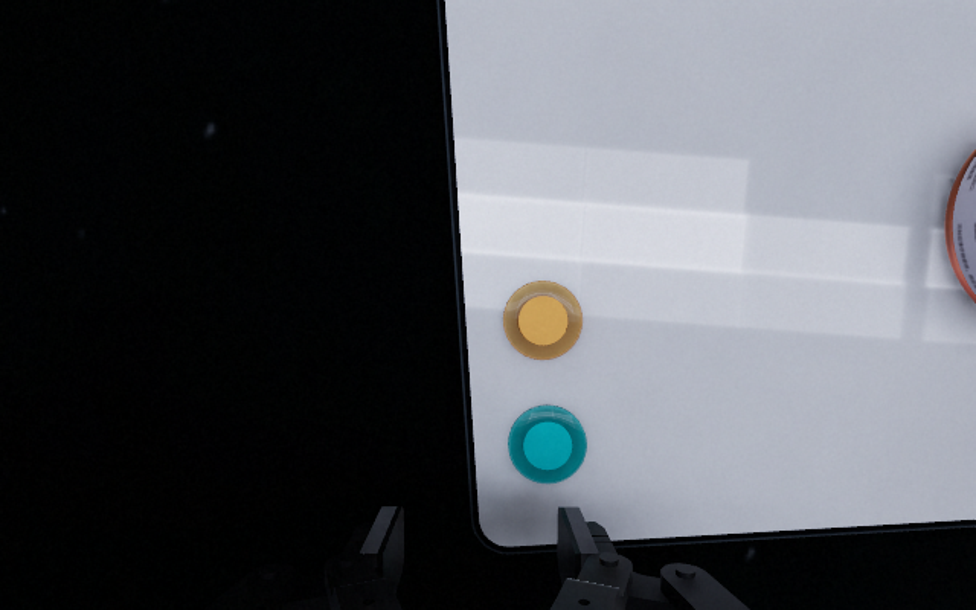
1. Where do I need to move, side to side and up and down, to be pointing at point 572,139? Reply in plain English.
3.4cm right and 13.8cm up in the tool frame.
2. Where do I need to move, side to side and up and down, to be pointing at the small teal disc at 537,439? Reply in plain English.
2.1cm right and 2.6cm up in the tool frame.
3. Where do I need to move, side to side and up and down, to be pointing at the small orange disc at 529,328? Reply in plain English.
1.8cm right and 6.8cm up in the tool frame.
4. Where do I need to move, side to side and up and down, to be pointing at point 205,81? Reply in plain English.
10.5cm left and 16.1cm up in the tool frame.
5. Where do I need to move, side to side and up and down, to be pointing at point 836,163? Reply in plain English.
13.3cm right and 12.9cm up in the tool frame.
